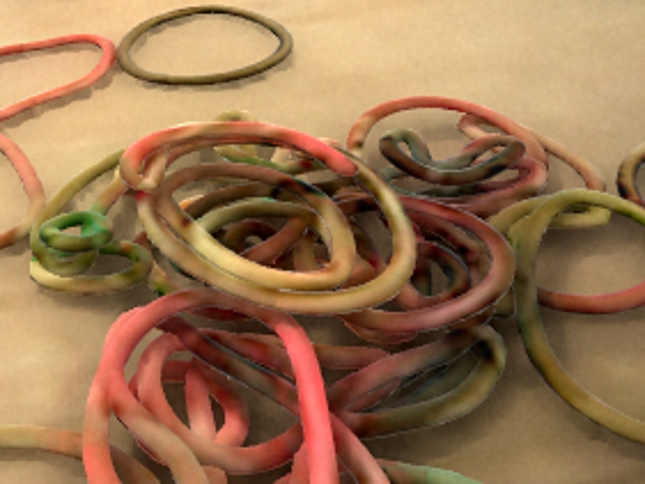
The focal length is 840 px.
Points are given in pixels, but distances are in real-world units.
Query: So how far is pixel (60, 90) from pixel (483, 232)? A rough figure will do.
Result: 9 centimetres
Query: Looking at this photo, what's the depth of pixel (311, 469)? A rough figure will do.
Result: 9 centimetres
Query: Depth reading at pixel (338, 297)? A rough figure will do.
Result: 10 centimetres
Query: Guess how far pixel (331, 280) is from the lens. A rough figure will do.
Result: 11 centimetres
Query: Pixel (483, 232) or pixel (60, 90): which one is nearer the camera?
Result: pixel (483, 232)
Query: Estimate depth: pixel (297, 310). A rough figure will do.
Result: 10 centimetres
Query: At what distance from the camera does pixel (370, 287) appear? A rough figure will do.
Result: 11 centimetres
